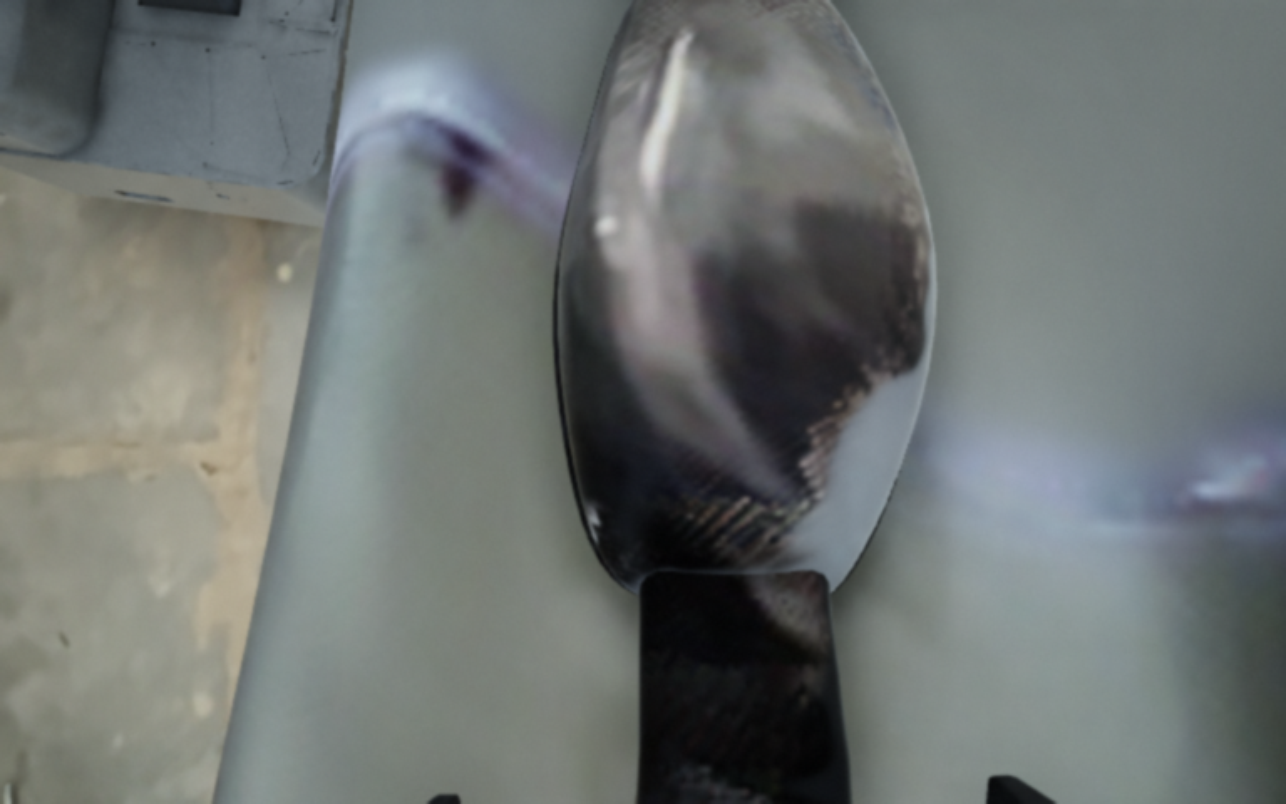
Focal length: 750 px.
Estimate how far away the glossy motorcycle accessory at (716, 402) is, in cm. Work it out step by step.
Actual size ~ 5.1 cm
Endpoints: (558, 402), (920, 402)
Size in the image = 920 - 558 = 362 px
Distance from the camera = focal length * actual size / size in the image = 750 * 5.1 / 362 = 10.6 cm
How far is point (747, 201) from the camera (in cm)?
9.6
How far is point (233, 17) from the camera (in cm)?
85.1
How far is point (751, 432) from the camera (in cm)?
10.1
